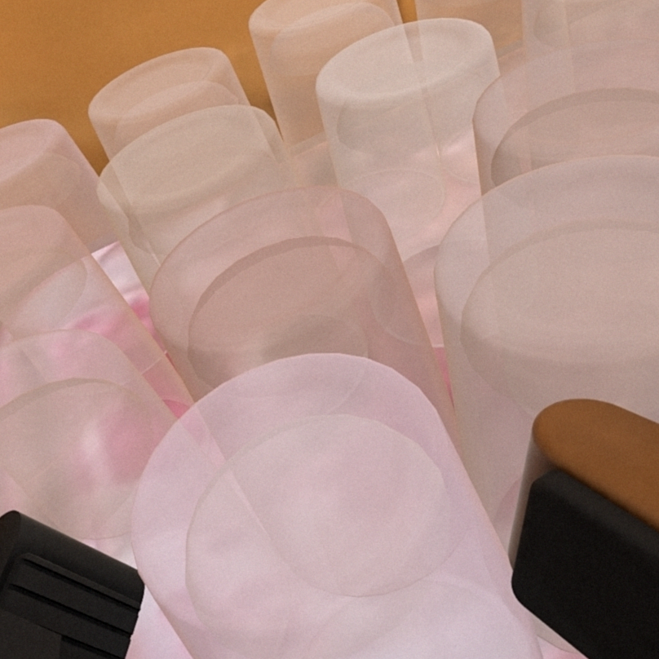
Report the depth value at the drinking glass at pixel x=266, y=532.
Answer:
10.2 centimeters
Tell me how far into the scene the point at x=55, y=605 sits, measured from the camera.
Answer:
10.2 centimeters
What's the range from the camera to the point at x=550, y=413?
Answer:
9.3 centimeters
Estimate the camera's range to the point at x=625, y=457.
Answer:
8.6 centimeters
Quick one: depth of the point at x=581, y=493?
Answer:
8.3 centimeters
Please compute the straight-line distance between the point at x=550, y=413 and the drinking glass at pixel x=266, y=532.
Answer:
4.2 centimeters
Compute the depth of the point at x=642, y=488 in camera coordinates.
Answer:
8.1 centimeters
